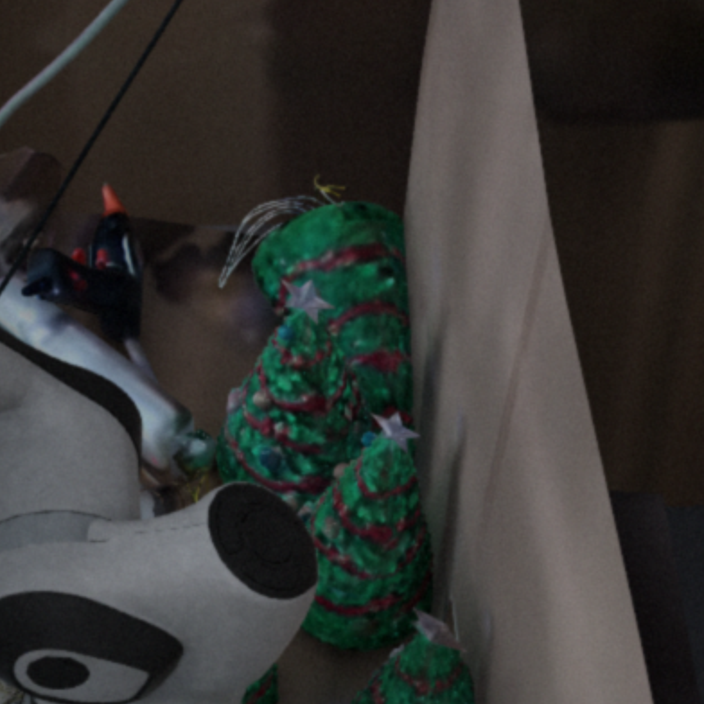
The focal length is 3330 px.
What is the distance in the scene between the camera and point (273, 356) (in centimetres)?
203.6

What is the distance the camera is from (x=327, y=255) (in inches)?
84.68

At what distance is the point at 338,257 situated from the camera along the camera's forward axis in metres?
2.152

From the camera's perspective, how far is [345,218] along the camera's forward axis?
2.157m

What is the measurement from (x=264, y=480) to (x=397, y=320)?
14.7 cm

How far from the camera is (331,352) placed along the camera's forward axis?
2.037 metres

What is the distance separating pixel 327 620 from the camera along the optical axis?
6.715ft

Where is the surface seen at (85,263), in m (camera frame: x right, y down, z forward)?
(-0.175, -0.058, 2.193)

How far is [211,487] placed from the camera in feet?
7.044

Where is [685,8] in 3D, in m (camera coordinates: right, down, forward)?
(0.254, -0.262, 2.545)

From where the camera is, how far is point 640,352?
9.442ft

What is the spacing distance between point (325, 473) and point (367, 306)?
126mm

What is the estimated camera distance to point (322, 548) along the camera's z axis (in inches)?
79.33

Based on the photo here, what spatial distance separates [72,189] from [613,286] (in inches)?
18.44

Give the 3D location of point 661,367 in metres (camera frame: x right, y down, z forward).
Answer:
(0.270, 0.013, 2.895)

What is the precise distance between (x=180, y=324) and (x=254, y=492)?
51.0 centimetres

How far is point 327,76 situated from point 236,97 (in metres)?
0.074
